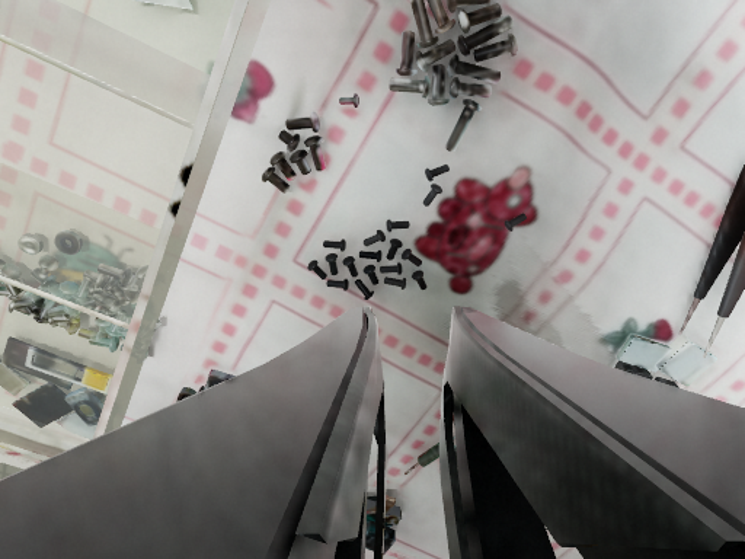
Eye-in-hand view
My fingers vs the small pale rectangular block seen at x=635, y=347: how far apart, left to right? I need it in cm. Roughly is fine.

right by 7

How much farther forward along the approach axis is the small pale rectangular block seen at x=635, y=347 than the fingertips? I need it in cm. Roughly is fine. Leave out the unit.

6

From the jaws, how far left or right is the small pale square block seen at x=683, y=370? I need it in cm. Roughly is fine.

right by 9

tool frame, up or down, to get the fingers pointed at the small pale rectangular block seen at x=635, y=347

down

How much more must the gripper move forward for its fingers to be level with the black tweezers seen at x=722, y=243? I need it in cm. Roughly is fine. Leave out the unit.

6

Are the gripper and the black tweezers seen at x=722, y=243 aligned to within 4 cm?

No

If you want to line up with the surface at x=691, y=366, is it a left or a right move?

right

